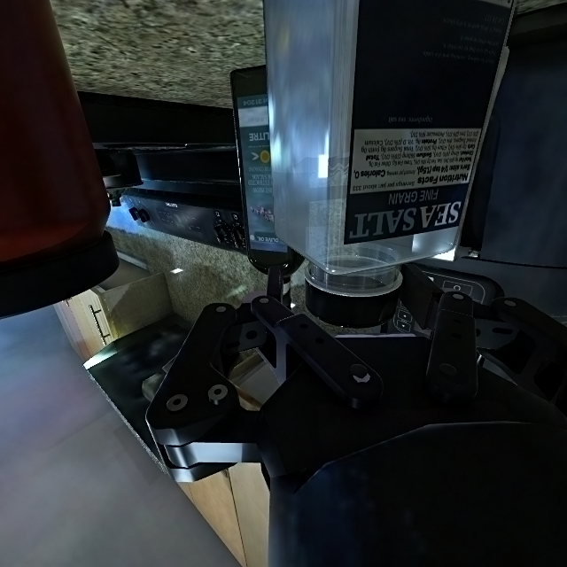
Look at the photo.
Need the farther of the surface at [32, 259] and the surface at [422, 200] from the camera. The surface at [422, 200].
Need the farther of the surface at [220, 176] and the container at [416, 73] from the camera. The surface at [220, 176].
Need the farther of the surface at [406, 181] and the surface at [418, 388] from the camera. The surface at [406, 181].
